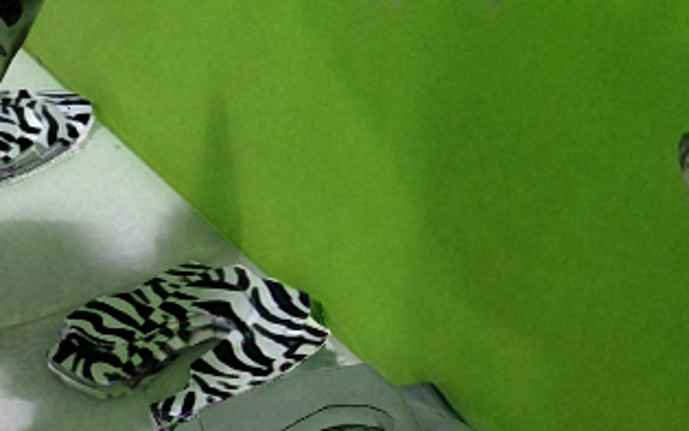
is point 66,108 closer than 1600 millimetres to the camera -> yes
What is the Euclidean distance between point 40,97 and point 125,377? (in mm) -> approximately 404 millimetres
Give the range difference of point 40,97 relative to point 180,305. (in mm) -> approximately 267 millimetres
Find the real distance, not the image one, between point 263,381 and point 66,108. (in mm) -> approximately 420 millimetres
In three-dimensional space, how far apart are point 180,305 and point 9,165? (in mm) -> approximately 247 millimetres
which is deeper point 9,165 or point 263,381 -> point 9,165
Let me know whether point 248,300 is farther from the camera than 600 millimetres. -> yes
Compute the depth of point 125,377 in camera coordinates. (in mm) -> approximately 927 millimetres
